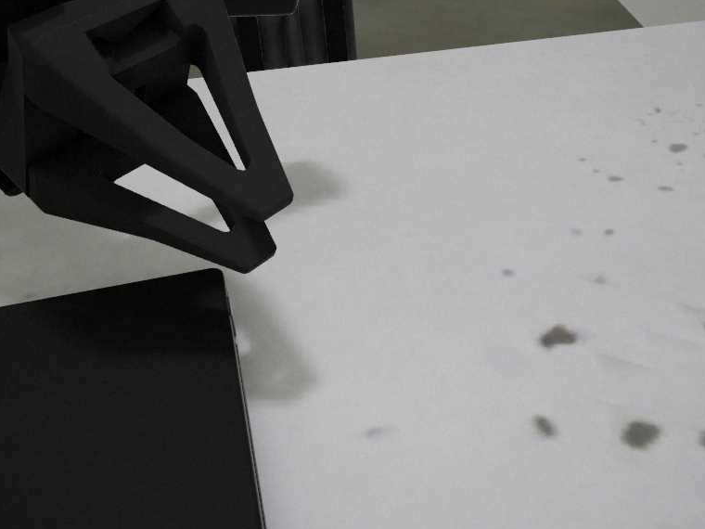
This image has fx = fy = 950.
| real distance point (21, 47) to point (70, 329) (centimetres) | 9.8 |
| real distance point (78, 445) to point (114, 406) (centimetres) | 1.7 |
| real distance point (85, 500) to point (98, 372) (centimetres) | 5.3 |
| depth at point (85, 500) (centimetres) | 25.6 |
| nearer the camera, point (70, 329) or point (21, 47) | point (21, 47) |
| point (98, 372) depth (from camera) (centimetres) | 29.9 |
